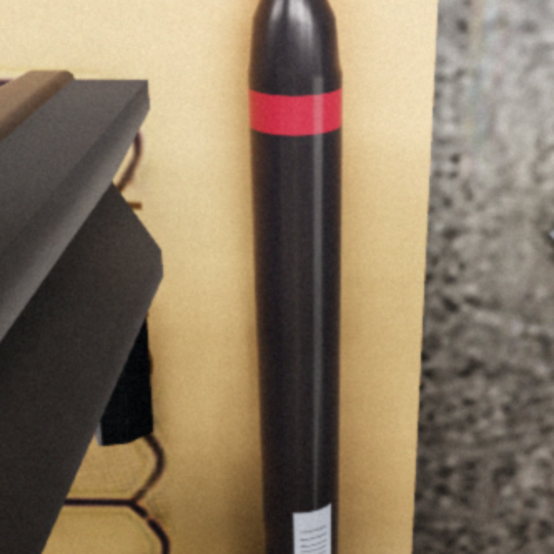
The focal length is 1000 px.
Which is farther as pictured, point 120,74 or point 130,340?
point 120,74

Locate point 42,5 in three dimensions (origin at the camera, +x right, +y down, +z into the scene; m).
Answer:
(-0.031, -0.036, 0.135)

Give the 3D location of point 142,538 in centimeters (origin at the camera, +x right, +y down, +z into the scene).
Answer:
(-2.2, 4.2, 16.9)

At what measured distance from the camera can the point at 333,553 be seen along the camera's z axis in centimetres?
15.7

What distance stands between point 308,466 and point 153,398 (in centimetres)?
2.7

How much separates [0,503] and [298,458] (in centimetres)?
8.5

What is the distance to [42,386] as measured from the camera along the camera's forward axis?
76mm

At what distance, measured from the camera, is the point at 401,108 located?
0.447 feet

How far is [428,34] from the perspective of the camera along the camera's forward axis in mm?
132

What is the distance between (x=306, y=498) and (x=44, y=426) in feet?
0.268

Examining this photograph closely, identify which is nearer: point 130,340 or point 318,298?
point 130,340

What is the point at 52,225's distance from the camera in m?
0.071

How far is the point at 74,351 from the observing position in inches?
3.25

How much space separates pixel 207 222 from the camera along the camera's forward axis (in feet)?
0.477

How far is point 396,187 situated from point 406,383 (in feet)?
0.105

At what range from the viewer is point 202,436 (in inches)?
6.31
